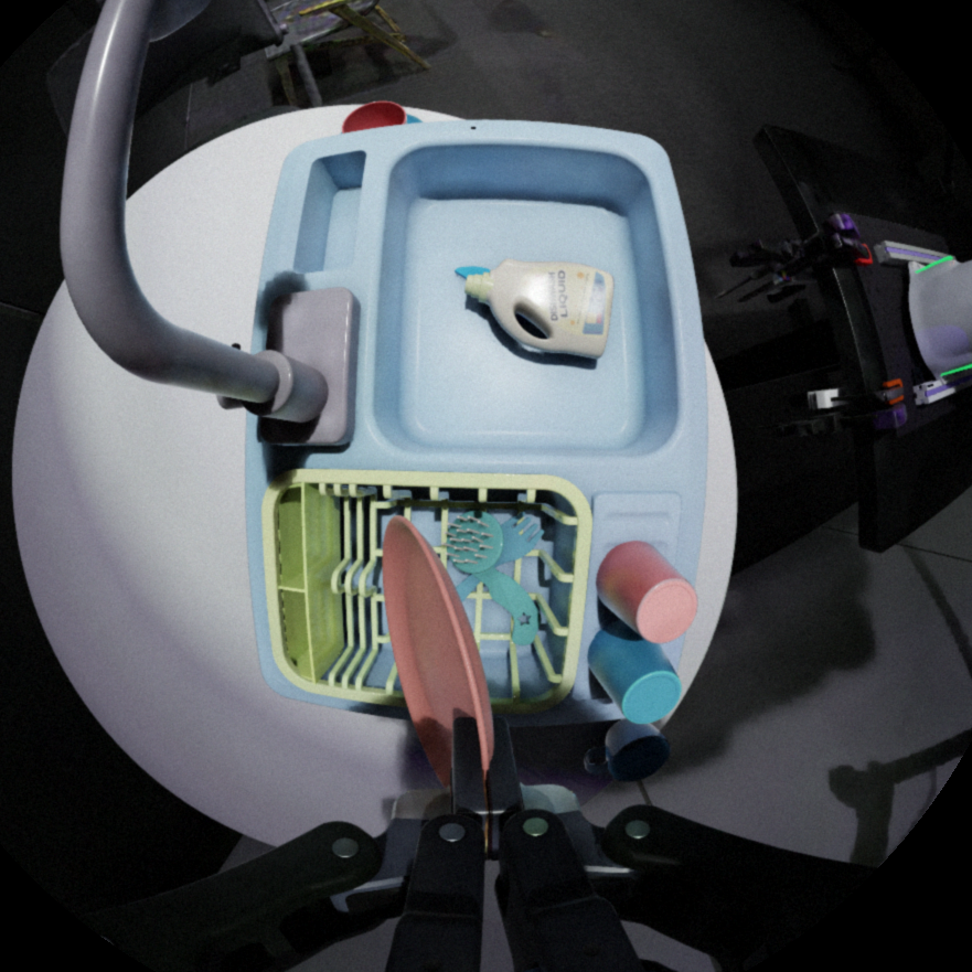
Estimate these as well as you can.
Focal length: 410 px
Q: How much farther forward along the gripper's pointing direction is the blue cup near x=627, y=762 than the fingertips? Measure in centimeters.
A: approx. 18.7 centimeters
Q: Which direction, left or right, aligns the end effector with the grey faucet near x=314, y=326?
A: left
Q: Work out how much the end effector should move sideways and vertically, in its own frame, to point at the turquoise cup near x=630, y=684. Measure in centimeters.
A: 7.3 centimeters to the right; 2.2 centimeters down
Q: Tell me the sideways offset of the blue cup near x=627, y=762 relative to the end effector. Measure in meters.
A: 0.158 meters to the right
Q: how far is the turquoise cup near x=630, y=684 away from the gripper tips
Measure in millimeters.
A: approx. 94 millimeters
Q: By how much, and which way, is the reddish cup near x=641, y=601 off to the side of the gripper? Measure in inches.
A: 2.8 inches to the right
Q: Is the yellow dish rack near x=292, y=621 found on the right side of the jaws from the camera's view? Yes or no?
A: no
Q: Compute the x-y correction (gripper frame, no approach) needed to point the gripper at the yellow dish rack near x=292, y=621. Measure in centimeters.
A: 10.7 centimeters to the left; 2.5 centimeters down
